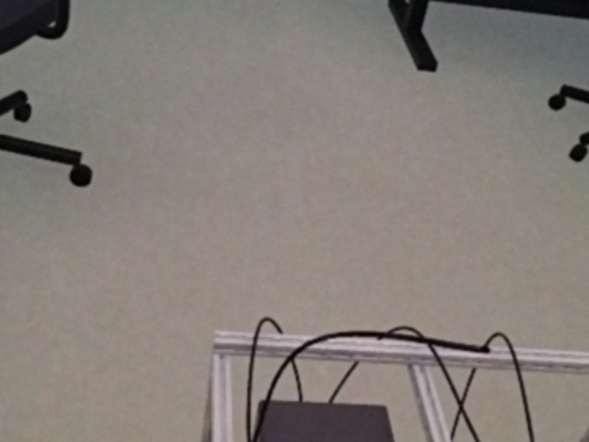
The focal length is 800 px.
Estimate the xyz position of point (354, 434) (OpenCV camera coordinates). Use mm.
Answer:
(71, 251, 930)

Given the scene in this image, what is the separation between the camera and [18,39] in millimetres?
1720

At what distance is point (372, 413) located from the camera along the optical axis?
0.963m

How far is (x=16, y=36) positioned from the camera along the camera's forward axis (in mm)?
1711

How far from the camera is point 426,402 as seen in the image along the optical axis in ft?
2.991

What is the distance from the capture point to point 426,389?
3.073ft

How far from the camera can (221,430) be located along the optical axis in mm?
839

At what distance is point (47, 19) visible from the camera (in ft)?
5.977

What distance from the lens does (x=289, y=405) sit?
952mm

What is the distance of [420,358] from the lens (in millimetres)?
960

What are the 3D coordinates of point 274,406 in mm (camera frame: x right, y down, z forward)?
(-23, 221, 947)

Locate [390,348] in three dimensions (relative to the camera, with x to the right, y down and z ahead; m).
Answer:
(0.114, 0.151, 0.946)
